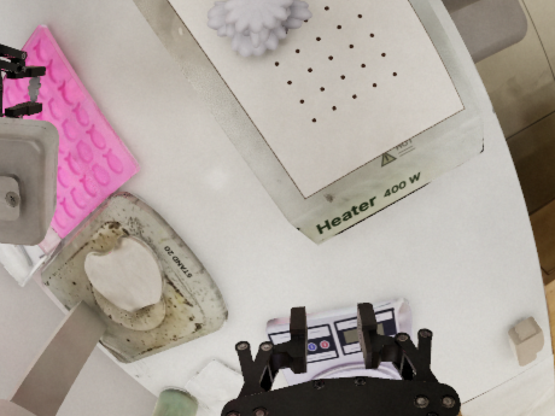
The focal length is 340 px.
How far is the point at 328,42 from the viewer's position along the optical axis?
132 millimetres

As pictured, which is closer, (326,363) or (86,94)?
(86,94)

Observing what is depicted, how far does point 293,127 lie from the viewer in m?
0.148

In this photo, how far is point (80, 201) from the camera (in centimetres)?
33.0

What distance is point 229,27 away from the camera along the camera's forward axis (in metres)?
0.127

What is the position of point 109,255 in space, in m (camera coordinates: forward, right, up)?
(0.333, -0.183, -0.047)

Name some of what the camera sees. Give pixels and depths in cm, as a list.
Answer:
- scalloped ornament (250, 9): 11.8 cm

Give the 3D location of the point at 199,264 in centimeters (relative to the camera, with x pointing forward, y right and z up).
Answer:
(35.1, -8.4, -5.9)

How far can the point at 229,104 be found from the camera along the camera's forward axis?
19.5 centimetres

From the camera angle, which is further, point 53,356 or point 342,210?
point 53,356

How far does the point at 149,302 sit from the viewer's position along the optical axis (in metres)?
0.352

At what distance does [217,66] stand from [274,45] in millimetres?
27

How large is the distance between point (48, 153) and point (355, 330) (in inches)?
13.60

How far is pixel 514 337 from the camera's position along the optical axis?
34.5cm

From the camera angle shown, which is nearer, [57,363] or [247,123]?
[247,123]

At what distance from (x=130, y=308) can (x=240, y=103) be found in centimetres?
31.0

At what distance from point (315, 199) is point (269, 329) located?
21.2 centimetres

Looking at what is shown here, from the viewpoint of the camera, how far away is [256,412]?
10.8cm
